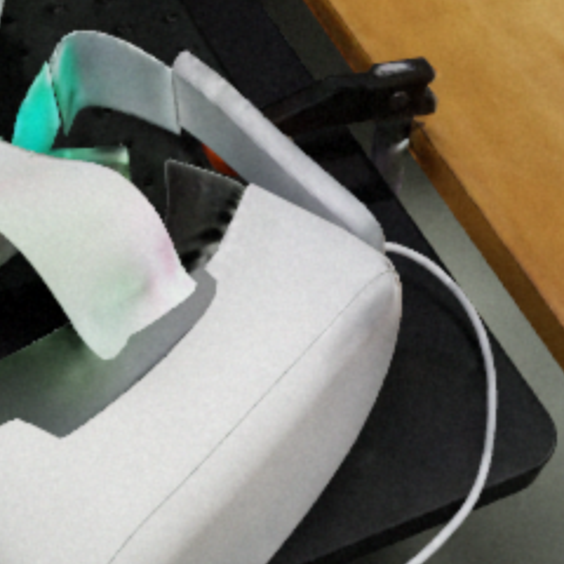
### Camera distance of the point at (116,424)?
330 mm.

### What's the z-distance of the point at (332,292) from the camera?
363 mm.

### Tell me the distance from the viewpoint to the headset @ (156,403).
335 mm.

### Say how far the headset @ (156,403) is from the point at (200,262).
54 mm.

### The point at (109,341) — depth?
343 mm.

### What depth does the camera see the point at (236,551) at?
351 mm.

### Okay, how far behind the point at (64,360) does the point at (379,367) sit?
60 mm.

